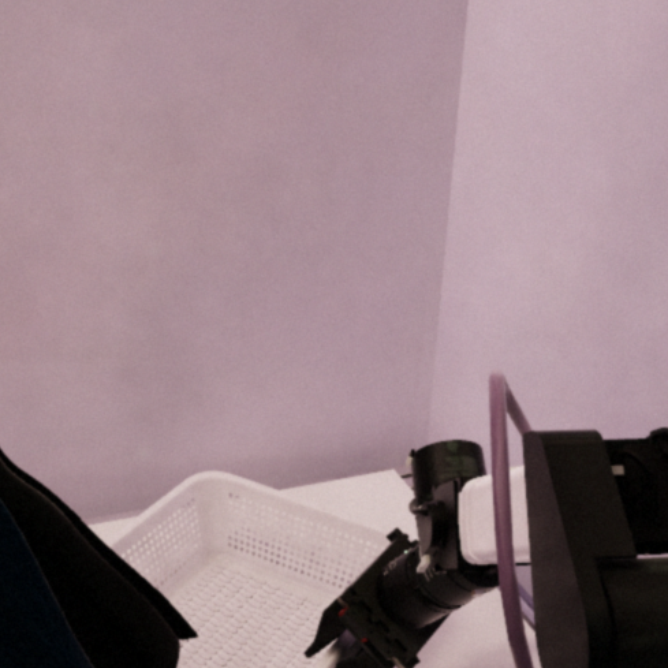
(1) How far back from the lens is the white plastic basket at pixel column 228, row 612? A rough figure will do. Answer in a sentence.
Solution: The photo places the white plastic basket at pixel column 228, row 612 at a depth of 1.00 m.
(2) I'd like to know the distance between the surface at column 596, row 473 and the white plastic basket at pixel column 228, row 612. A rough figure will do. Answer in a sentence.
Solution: The estimated distance from the white plastic basket at pixel column 228, row 612 to the surface at column 596, row 473 is 0.63 m.
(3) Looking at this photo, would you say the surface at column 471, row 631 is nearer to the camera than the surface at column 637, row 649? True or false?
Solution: false
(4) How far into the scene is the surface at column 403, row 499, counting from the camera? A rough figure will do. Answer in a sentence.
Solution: The distance between the lens and the surface at column 403, row 499 is 1.21 m.
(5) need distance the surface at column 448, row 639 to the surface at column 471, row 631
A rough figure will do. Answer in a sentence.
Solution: A string stretched from the surface at column 448, row 639 to the surface at column 471, row 631 would measure 0.03 m.
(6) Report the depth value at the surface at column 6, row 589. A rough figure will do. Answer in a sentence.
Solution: The distance from the camera to the surface at column 6, row 589 is 0.51 m.
